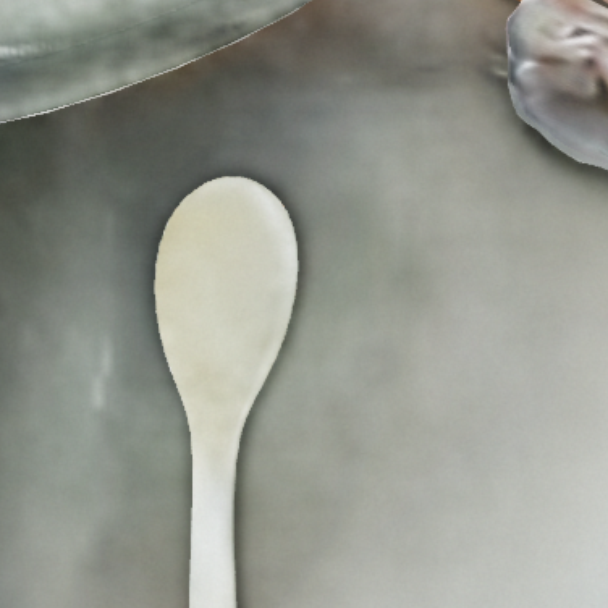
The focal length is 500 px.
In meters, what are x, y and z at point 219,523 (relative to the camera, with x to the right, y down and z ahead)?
(-0.044, 0.111, 0.232)

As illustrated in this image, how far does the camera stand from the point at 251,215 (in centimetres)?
26.9

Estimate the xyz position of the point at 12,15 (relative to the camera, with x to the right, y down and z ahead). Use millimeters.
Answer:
(-101, -97, 129)

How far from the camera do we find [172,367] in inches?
9.98

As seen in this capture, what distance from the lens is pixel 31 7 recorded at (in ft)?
0.424

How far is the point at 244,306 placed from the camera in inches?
10.29

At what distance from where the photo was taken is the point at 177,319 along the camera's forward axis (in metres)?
0.260

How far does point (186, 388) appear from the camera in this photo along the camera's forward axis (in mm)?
250

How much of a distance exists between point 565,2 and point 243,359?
327mm

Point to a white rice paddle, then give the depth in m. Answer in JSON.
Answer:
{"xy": [204, 287], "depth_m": 0.265}

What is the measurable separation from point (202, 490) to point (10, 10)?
0.745ft

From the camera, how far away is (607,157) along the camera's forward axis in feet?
0.833

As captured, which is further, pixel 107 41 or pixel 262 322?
pixel 262 322

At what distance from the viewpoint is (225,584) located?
8.86 inches

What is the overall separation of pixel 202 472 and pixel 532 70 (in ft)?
0.991

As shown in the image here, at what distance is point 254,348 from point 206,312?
1.30 inches
